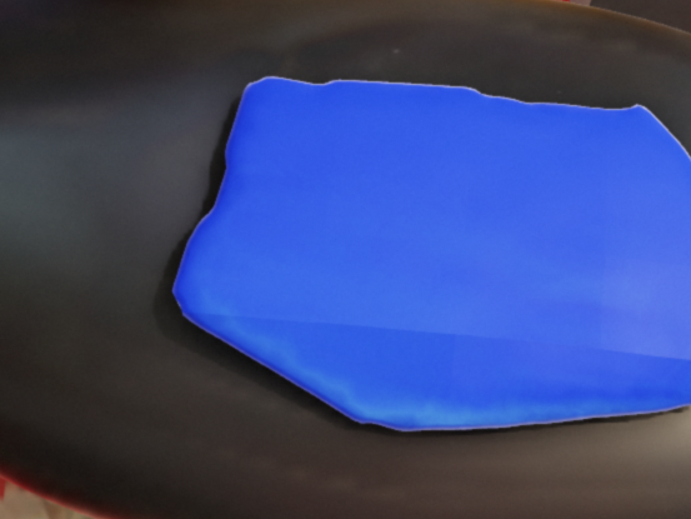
i need the depth for the blue cloth located at column 626, row 310
Options: 573 millimetres | 394 millimetres
Answer: 573 millimetres
Estimate the camera's range to pixel column 340, row 399.
Options: 155 millimetres | 579 millimetres | 300 millimetres
Answer: 579 millimetres
What's the 3D distance the blue cloth located at column 626, row 310 to pixel column 670, row 327?
Options: 39 millimetres | 22 millimetres
Answer: 22 millimetres
how far away is pixel column 33, row 181 from the camera in this shot
Options: 315 millimetres | 645 millimetres | 154 millimetres
Answer: 645 millimetres
What distance is pixel column 670, row 327 from the camera at?
Options: 168 millimetres | 310 millimetres | 571 millimetres
Answer: 571 millimetres
What's the z-distance of pixel column 133, row 384 from the camera?
Options: 618 millimetres | 427 millimetres
Answer: 618 millimetres
